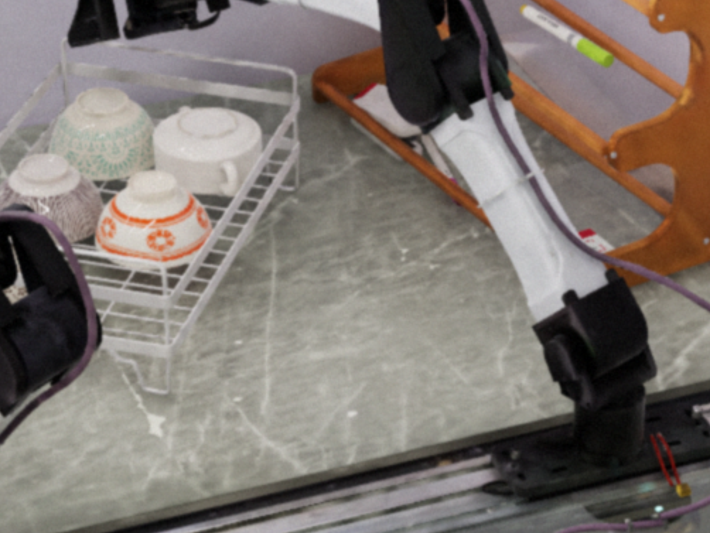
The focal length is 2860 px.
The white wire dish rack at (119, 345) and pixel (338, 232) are 0.3 meters apart.
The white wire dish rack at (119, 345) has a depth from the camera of 2.6 meters.
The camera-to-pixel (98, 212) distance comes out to 2.8 meters.
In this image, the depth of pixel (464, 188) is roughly 3.0 meters.
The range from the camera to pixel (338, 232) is 2.9 meters.
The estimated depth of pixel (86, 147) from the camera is 2.9 meters.
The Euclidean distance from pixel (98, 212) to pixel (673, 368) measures 0.6 meters.
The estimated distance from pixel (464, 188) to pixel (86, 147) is 0.4 meters.
